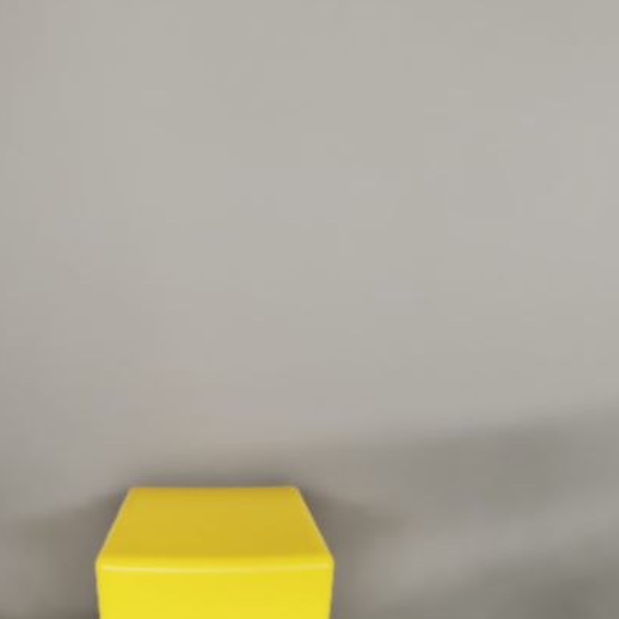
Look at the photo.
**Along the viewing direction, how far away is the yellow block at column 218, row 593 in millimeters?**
94 mm.

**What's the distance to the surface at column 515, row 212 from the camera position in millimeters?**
Estimated at 166 mm.

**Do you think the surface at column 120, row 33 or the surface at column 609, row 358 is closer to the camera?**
The surface at column 120, row 33, I think.

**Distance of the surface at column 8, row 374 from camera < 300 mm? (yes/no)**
Yes.

